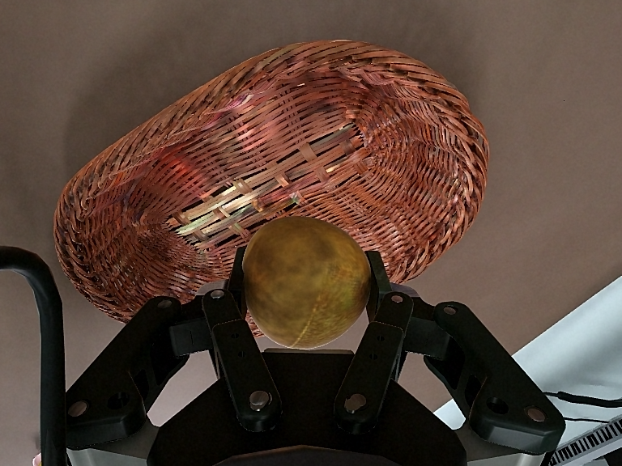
Question: What distance is the brown wicker basket at (151, 184) from the camera at?
Answer: 14 inches

Question: The greenish-brown kiwi at (293, 290) is how far from the brown wicker basket at (151, 184)?
Answer: 9 inches

Question: If I'm looking through this camera, how far away is the greenish-brown kiwi at (293, 290)?
Answer: 7 inches

Question: The spot at pixel (177, 160) — depth?
Answer: 13 inches

